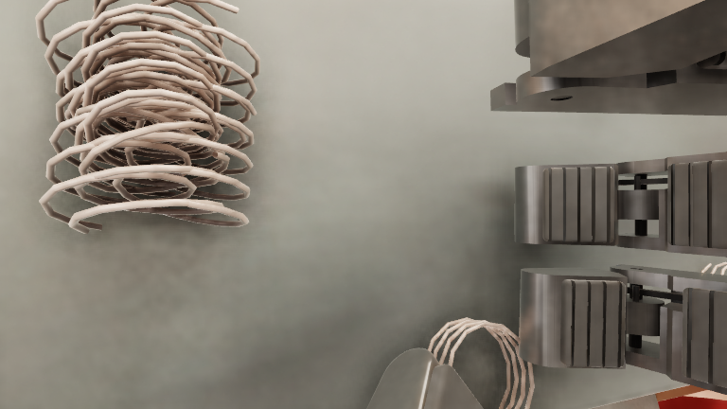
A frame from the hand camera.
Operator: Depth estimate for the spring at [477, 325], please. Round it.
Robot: 10 centimetres
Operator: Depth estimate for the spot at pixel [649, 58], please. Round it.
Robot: 5 centimetres
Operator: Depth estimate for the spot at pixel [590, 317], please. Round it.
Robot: 10 centimetres
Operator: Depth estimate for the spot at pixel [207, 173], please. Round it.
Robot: 8 centimetres
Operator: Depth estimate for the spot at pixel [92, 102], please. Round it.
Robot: 8 centimetres
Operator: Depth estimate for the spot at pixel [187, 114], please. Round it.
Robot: 8 centimetres
